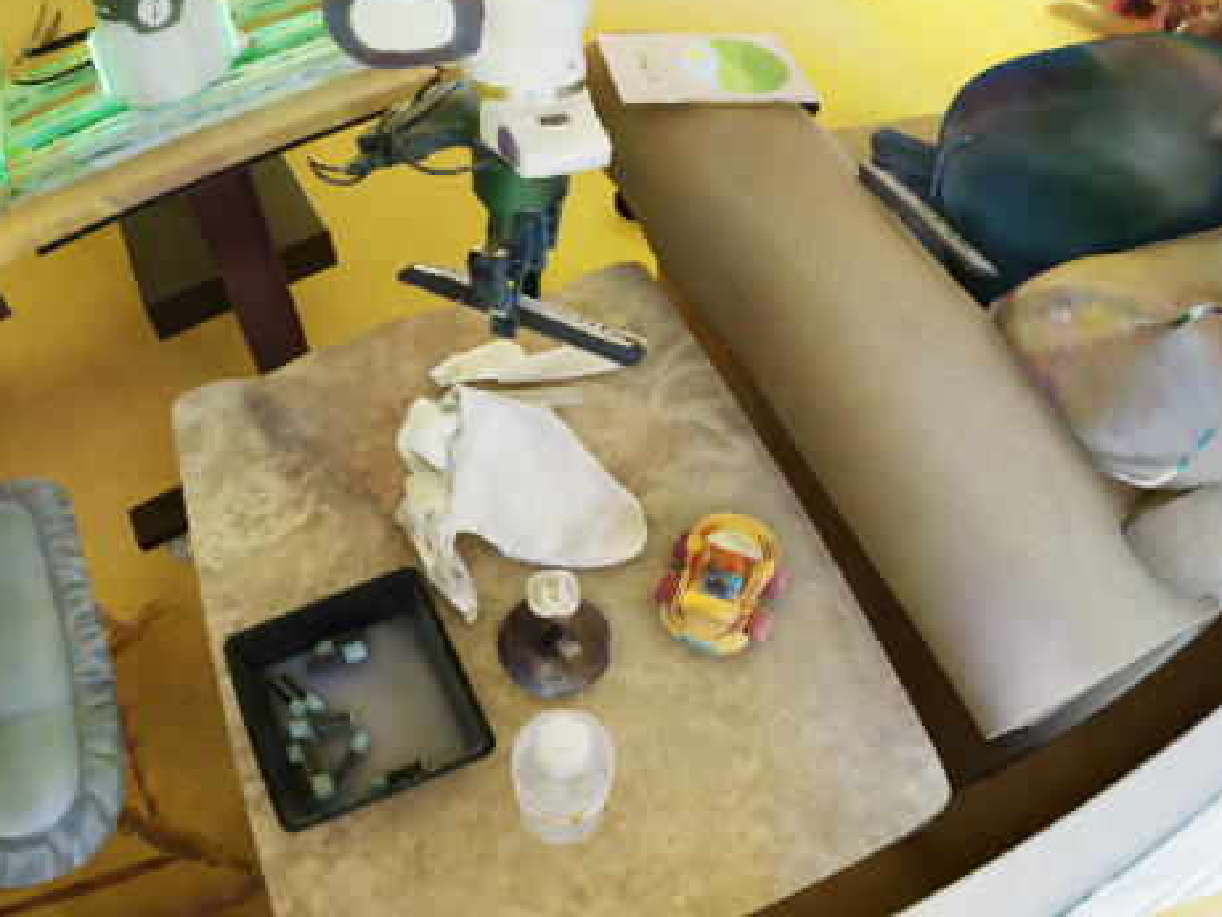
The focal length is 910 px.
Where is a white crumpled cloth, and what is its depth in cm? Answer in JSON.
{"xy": [547, 504], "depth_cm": 76.5}
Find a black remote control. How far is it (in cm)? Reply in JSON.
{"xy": [608, 348], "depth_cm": 72.2}
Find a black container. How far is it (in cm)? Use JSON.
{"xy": [454, 732], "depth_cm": 68.6}
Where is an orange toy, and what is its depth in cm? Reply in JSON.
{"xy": [719, 552], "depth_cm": 70.8}
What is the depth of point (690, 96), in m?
0.912
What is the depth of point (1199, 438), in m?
0.502
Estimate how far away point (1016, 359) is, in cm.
69.3
